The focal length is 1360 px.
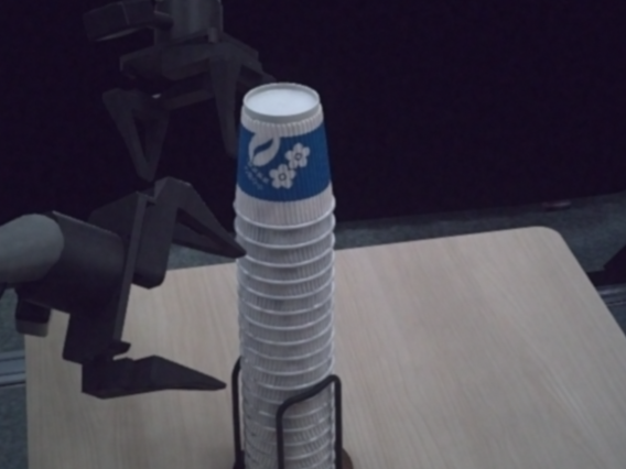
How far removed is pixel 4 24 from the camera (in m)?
2.351

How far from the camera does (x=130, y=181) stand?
8.382ft

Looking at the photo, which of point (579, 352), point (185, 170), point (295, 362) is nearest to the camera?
point (295, 362)

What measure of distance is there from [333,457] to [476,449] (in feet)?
0.463

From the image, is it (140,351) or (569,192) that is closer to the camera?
(140,351)

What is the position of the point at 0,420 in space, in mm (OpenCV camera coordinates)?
(-515, 306, 2238)

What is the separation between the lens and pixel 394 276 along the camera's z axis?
1471mm

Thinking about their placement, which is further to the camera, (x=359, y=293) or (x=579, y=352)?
(x=359, y=293)

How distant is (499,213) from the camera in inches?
108.32

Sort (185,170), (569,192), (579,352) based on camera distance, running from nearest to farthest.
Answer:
(579,352)
(185,170)
(569,192)

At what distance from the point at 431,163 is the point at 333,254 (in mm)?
1570

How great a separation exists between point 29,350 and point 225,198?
125.2 centimetres

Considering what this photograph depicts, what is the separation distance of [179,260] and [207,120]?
294mm

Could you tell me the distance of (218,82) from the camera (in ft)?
3.555

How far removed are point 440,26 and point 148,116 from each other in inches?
54.59

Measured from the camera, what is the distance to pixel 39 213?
8.399 ft

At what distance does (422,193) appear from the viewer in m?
2.667

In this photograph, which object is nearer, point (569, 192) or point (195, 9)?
point (195, 9)

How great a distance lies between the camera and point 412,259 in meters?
1.499

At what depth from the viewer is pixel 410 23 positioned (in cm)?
246.1

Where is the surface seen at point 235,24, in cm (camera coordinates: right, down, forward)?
(-13.8, -37.2, 241.0)

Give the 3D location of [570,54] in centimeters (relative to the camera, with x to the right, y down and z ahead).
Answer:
(48.5, -33.9, 256.2)

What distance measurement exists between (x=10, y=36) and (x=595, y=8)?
3.490 feet
